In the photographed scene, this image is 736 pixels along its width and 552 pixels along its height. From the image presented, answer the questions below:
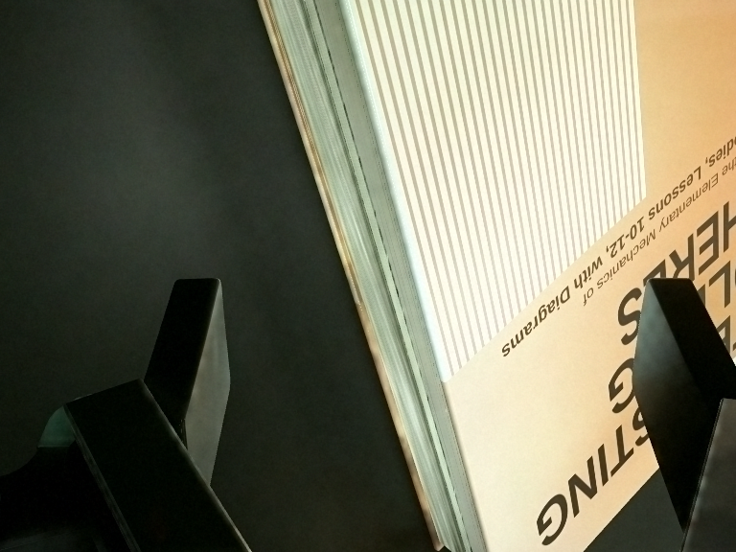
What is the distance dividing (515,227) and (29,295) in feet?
0.387

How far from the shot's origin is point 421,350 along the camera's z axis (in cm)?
27.4

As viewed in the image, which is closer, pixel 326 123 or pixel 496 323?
pixel 326 123

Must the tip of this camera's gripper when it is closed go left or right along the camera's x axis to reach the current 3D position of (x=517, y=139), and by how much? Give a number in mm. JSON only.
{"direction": "right", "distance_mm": 26}

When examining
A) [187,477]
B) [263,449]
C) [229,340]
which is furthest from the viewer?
[263,449]

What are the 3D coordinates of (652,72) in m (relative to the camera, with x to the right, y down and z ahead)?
(0.076, -0.055, 0.279)

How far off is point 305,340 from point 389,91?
98 mm

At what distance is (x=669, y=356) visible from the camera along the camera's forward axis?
149mm

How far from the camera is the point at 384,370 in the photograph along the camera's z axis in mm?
315

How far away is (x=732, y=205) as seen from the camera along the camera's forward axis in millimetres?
340

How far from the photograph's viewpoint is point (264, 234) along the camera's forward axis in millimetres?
265

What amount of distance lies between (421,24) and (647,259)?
136 millimetres

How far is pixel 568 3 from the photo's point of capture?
24.4 centimetres

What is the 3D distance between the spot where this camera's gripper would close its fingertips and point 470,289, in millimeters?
87

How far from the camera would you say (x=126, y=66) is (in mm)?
220

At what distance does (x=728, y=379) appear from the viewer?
138 millimetres

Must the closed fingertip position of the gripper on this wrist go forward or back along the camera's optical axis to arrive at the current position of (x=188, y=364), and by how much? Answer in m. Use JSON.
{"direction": "back", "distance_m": 0.033}

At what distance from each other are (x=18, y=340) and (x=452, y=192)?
103 millimetres

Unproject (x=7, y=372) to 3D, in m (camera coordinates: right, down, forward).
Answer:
(-0.080, 0.021, 0.230)

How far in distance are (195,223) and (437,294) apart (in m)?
0.061

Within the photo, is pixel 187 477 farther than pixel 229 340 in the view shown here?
No

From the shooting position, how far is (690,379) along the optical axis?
14.0cm

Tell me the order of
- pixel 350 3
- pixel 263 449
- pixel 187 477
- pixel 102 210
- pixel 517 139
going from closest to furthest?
pixel 187 477, pixel 350 3, pixel 102 210, pixel 517 139, pixel 263 449

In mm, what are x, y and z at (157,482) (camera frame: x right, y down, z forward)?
(-22, 21, 106)

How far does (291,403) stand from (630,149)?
11.9 centimetres

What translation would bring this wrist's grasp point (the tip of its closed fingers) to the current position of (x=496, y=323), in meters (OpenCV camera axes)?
(0.024, 0.007, 0.099)

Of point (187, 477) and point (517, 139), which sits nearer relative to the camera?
point (187, 477)
